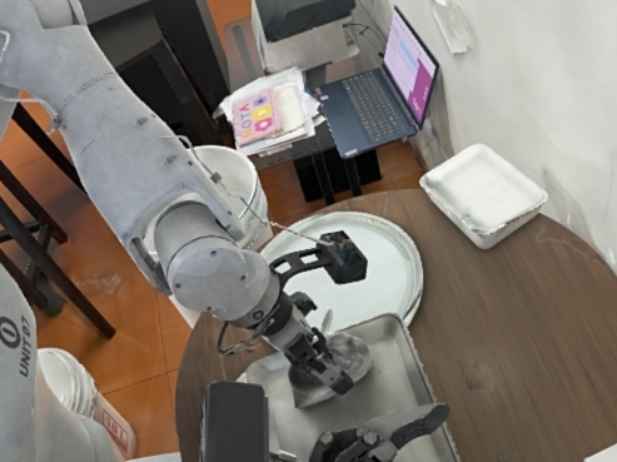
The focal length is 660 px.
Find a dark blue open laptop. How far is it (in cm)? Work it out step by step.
Location: (374, 120)
Opposite edges: (335, 141), (427, 48)
Size in the image = √((427 − 335)² + (141 − 48)²) = 131 px
Actual size ≈ 37.7 cm
Depth = focal length × actual size ÷ size in the image = 660 × 37.7 ÷ 131 = 189.9 cm
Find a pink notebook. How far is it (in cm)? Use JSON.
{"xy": [247, 112], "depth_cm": 195.5}
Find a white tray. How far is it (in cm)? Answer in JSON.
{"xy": [494, 207], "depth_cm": 115.3}
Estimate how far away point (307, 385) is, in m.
0.806
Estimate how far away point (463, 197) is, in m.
1.181
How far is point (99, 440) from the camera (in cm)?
90.6
